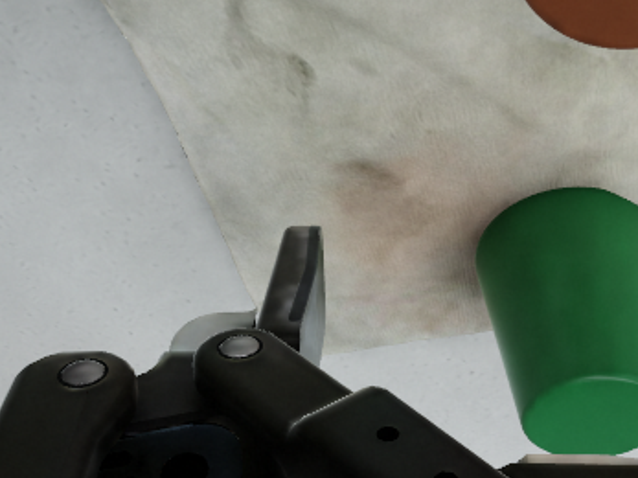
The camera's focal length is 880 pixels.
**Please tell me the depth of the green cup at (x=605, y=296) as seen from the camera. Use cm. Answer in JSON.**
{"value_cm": 30.2}

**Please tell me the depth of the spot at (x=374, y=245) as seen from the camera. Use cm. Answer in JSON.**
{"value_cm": 36.8}

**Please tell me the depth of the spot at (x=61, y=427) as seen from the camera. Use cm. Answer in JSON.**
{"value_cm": 10.3}

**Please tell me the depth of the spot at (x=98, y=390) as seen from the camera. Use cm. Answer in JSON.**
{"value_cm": 10.9}

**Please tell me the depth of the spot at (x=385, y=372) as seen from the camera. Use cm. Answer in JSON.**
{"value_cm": 43.5}

